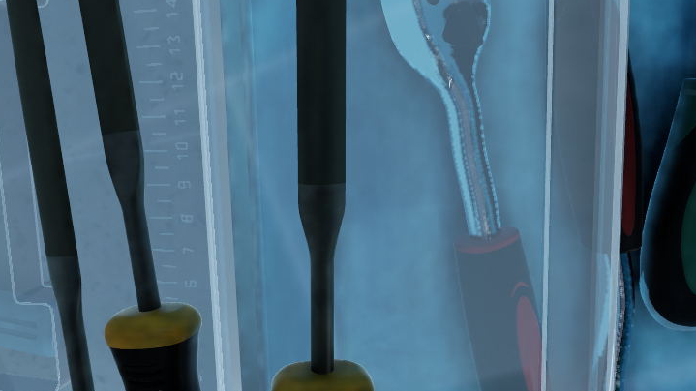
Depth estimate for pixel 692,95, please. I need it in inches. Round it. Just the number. 6
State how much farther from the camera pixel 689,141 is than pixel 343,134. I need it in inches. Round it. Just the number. 2
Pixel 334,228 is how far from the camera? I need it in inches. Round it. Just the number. 4
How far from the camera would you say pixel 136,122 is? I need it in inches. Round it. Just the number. 4
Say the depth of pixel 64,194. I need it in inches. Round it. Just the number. 4
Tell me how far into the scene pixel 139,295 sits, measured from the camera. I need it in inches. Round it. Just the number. 4
